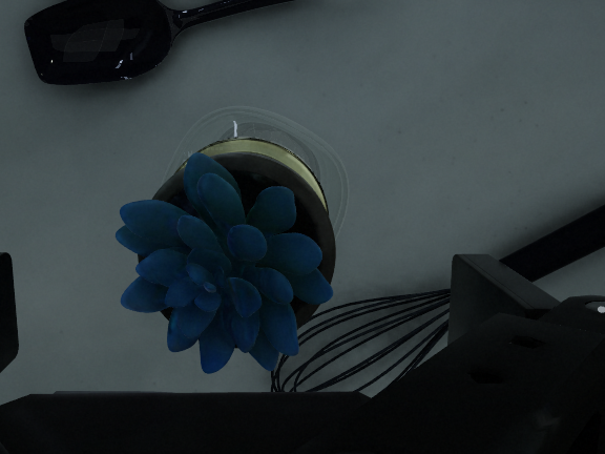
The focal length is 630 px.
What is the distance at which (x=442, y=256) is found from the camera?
0.425 m

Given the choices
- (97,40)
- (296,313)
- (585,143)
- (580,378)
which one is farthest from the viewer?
(585,143)

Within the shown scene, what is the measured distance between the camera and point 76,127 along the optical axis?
0.405 metres

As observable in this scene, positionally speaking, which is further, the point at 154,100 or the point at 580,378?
the point at 154,100

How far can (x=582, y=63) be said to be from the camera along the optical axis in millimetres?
405

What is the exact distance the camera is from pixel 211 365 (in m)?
0.176

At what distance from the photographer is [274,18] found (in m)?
0.395

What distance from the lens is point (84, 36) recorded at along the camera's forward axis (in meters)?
0.386

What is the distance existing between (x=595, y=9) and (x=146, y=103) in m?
0.285

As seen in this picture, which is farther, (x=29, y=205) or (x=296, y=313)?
(x=29, y=205)

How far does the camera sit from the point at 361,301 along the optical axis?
413 mm

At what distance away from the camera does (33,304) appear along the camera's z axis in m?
0.425

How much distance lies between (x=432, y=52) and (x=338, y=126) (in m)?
0.074

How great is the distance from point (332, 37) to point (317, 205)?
238mm

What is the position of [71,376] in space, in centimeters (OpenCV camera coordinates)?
(-16.1, 10.4, 43.5)

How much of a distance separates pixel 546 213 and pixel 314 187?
0.780 ft

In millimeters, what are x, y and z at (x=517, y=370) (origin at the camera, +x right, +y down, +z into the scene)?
(17, 11, 51)
